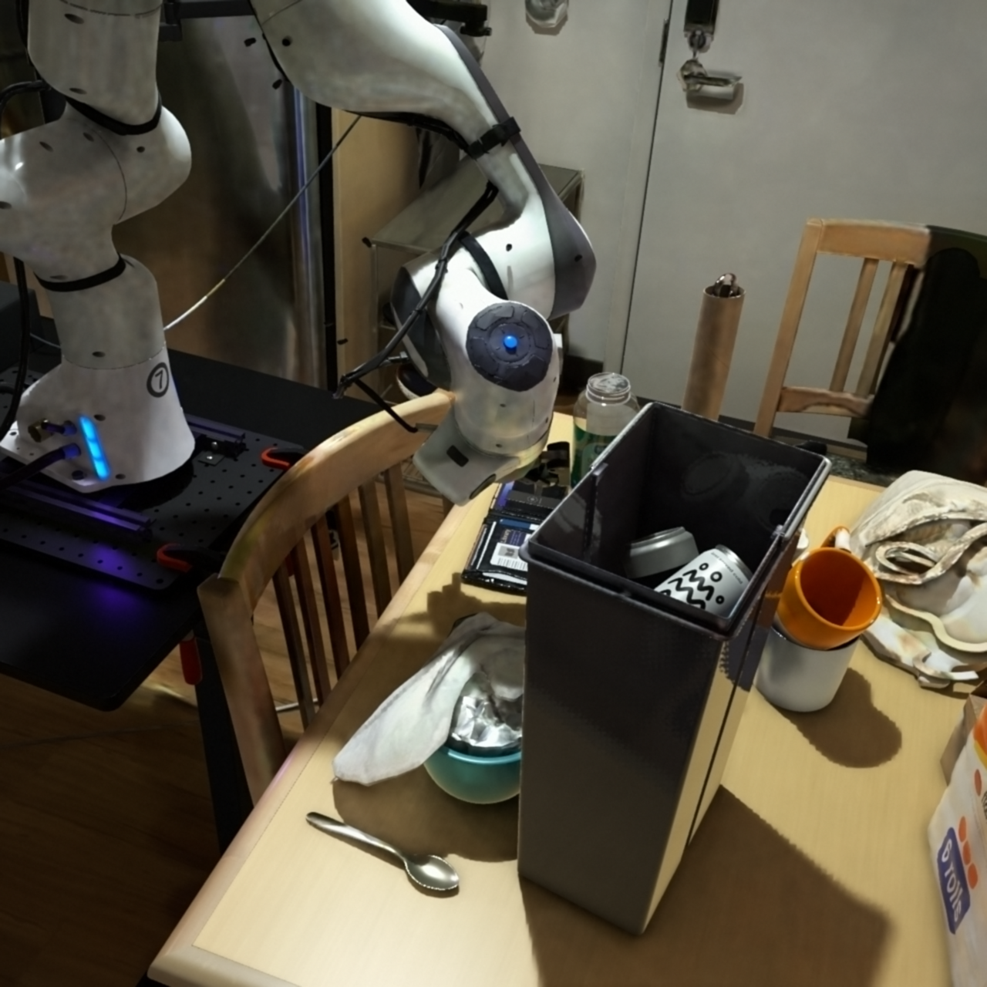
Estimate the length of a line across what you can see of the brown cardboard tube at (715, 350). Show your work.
Physical span ≈ 4.4 cm
Edge pixels: (693, 346), (732, 354)
Apparent span = sqrt((732 - 693)^2 + (354 - 346)^2) = 40 px
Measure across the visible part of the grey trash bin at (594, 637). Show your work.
Physical span ≈ 40.1 cm
Edge pixels: (541, 885), (707, 418)
Apparent span = sqrt((707 - 541)^2 + (885 - 418)^2) = 496 px
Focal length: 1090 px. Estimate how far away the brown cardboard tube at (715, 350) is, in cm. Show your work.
Distance from the camera = focal length * physical span / apparent span = 1090 * 4.4 / 40 = 119.9 cm
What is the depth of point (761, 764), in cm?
102.5
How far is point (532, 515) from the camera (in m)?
1.30
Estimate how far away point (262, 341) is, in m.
2.31
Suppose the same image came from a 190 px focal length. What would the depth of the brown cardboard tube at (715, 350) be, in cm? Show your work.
Distance from the camera = focal length * physical span / apparent span = 190 * 4.4 / 40 = 20.9 cm
